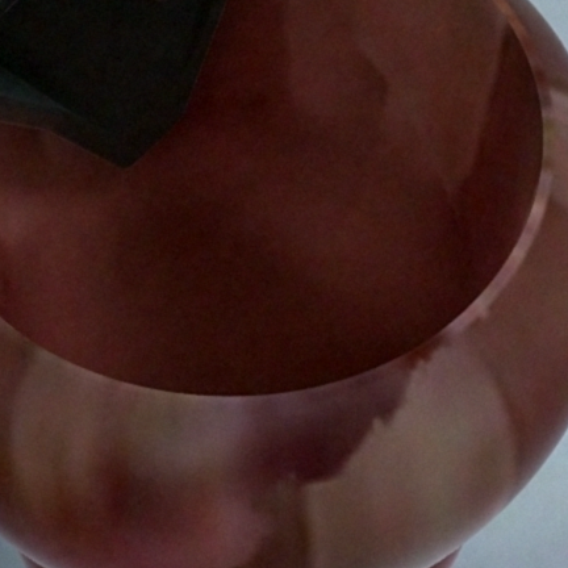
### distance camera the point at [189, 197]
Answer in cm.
28.7 cm

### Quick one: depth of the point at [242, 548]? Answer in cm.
21.8 cm

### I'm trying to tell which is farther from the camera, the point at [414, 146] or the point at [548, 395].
The point at [414, 146]

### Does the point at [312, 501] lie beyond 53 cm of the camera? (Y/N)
N

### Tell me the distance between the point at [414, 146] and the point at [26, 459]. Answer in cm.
8.1 cm

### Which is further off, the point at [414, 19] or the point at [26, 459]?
The point at [414, 19]

